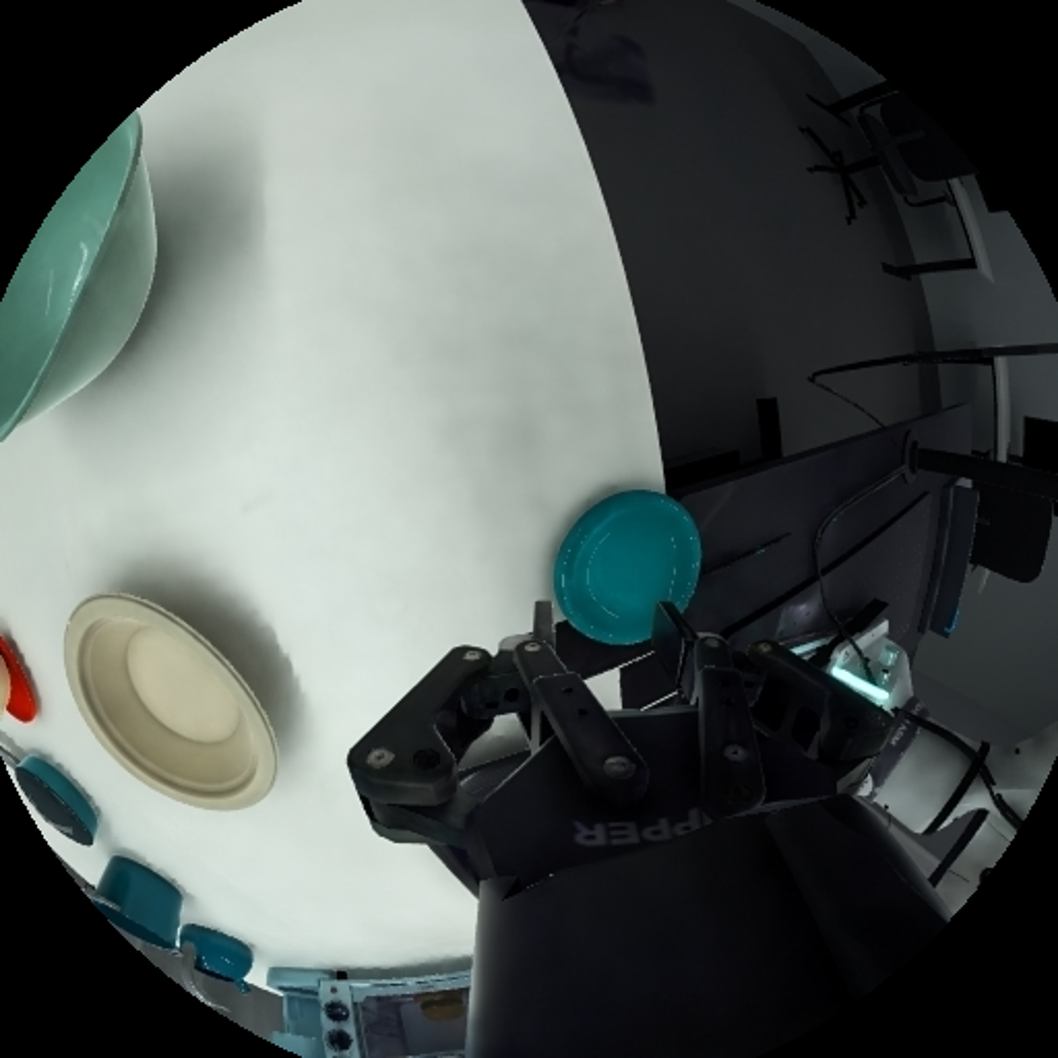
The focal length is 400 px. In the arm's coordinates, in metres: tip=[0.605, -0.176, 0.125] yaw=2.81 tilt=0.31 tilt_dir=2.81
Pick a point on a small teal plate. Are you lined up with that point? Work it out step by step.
Small teal plate: at (614, 608)
Where the gripper would land: (560, 579)
Gap right in the picture ≈ 0.040 m
Gap up in the picture ≈ -0.027 m
Picture right, in the arm's axes = (cos(yaw), sin(yaw)) = (cos(2.81), sin(2.81)) = (-0.946, 0.326)
Picture up, in the arm's axes = (-sin(yaw), cos(yaw)) = (-0.326, -0.946)
Move = gap right · picture right + gap up · picture up = 0.040 · (-0.946, 0.326) + (-0.027) · (-0.326, -0.946) = (-0.029, 0.039) m
Goal = tip + move = (0.605, -0.176) + (-0.029, 0.039) = (0.576, -0.137) m
Distance to move = √((-0.029)² + 0.039²) = 0.049 m
Lined up (within 0.02 m)? 0.049 ≥ 0.02, so no
